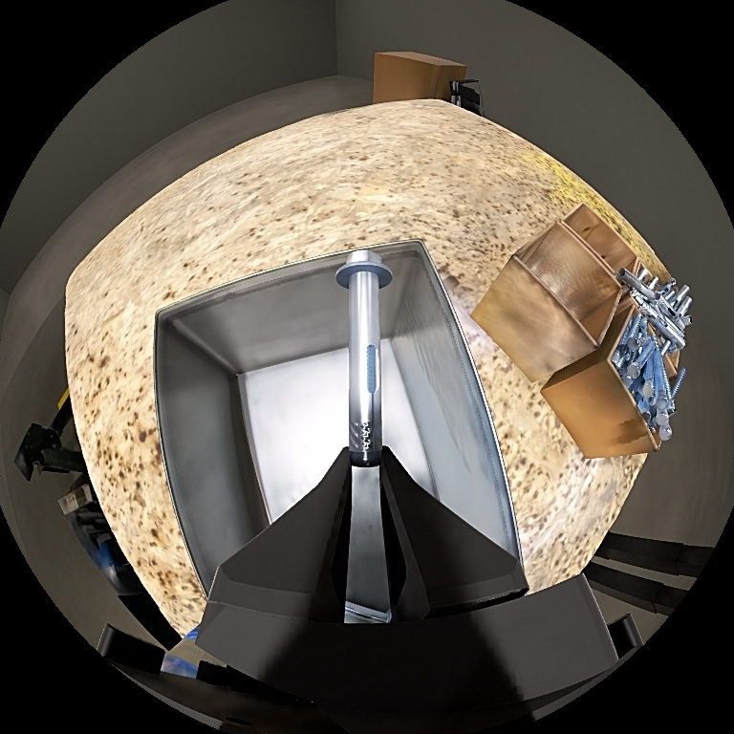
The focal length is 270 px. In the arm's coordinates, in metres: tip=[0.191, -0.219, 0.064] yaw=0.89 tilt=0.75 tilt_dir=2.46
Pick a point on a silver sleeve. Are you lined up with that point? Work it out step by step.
Silver sleeve: pixel (363, 328)
Where the gripper would land if lowered vertically: (364, 454)
Error right in the picture ≈ -0.001 m
Error up in the picture ≈ 0.047 m
Picture right, in the arm's axes = (cos(yaw), sin(yaw)) = (cos(0.89), sin(0.89)) = (0.629, 0.777)
Picture up, in the arm's axes = (-sin(yaw), cos(yaw)) = (-0.777, 0.629)
Move = error right × picture right + error up × picture up = -0.001 × (0.629, 0.777) + 0.047 × (-0.777, 0.629) = (-0.037, 0.029) m
New position = tip + move = (0.191, -0.219) + (-0.037, 0.029) = (0.154, -0.190) m
Length of the move = √((-0.037)² + 0.029²) = 0.047 m
Lined up (within 0.02 m)? 0.047 ≥ 0.02, so no
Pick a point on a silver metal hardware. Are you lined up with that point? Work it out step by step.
Silver metal hardware: pixel (371, 266)
Where the gripper would land if lowered vertically: (364, 454)
Error right in the picture ≈ 0.002 m
Error up in the picture ≈ 0.070 m
Picture right, in the arm's axes = (cos(yaw), sin(yaw)) = (cos(0.89), sin(0.89)) = (0.629, 0.777)
Picture up, in the arm's axes = (-sin(yaw), cos(yaw)) = (-0.777, 0.629)
Move = error right × picture right + error up × picture up = 0.002 × (0.629, 0.777) + 0.070 × (-0.777, 0.629) = (-0.053, 0.046) m
New position = tip + move = (0.191, -0.219) + (-0.053, 0.046) = (0.138, -0.173) m
Length of the move = √((-0.053)² + 0.046²) = 0.070 m
Lined up (within 0.02 m)? 0.070 ≥ 0.02, so no
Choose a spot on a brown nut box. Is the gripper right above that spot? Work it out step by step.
Brown nut box: pixel (609, 253)
Where the gripper would land if lowered vertically: (364, 454)
Error right in the picture ≈ 0.348 m
Error up in the picture ≈ 0.229 m
Picture right, in the arm's axes = (cos(yaw), sin(yaw)) = (cos(0.89), sin(0.89)) = (0.629, 0.777)
Picture up, in the arm's axes = (-sin(yaw), cos(yaw)) = (-0.777, 0.629)
Move = error right × picture right + error up × picture up = 0.348 × (0.629, 0.777) + 0.229 × (-0.777, 0.629) = (0.041, 0.414) m
New position = tip + move = (0.191, -0.219) + (0.041, 0.414) = (0.232, 0.195) m
Length of the move = √(0.041² + 0.414²) = 0.416 m
Lined up (within 0.02 m)? 0.416 ≥ 0.02, so no
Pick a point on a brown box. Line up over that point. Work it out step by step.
Brown box: pixel (566, 322)
Where the gripper would land if lowered vertically: (364, 454)
Error right in the picture ≈ 0.168 m
Error up in the picture ≈ 0.093 m
Picture right, in the arm's axes = (cos(yaw), sin(yaw)) = (cos(0.89), sin(0.89)) = (0.629, 0.777)
Picture up, in the arm's axes = (-sin(yaw), cos(yaw)) = (-0.777, 0.629)
Move = error right × picture right + error up × picture up = 0.168 × (0.629, 0.777) + 0.093 × (-0.777, 0.629) = (0.033, 0.189) m
New position = tip + move = (0.191, -0.219) + (0.033, 0.189) = (0.224, -0.030) m
Length of the move = √(0.033² + 0.189²) = 0.192 m
Lined up before the move (within 0.02 m)? 0.192 ≥ 0.02, so no
